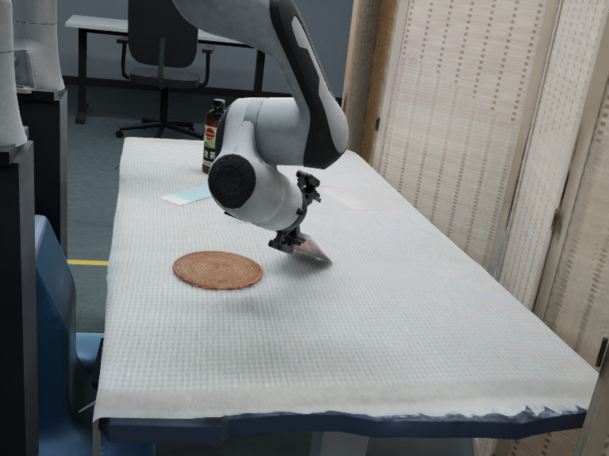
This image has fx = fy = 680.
Let me know how far beyond the point at (197, 413) the point at (178, 253) sits along the viewing direction. Roughly is fine. Spell it out. -> Forty-five centimetres
Let me know how far beyond the brown round woven coaster near (226, 278) the point at (46, 24) sits along the viewing direction. Roughly is fine. Spell it out. -> Twenty-seven centimetres
Let me know how far beyond the point at (373, 313) the point at (301, 226) sits along the viewing direction. Roughly is fine. Spell it out. -> Thirty-five centimetres
Measure the point at (347, 89) to the brown round woven coaster near (226, 278), straight line. Roughly is fine. Spell it out. -> One hundred nineteen centimetres
What's the z-distance of the point at (347, 89) from the camera? Roughly is fine. Spell it out. -> Two hundred twenty-one centimetres
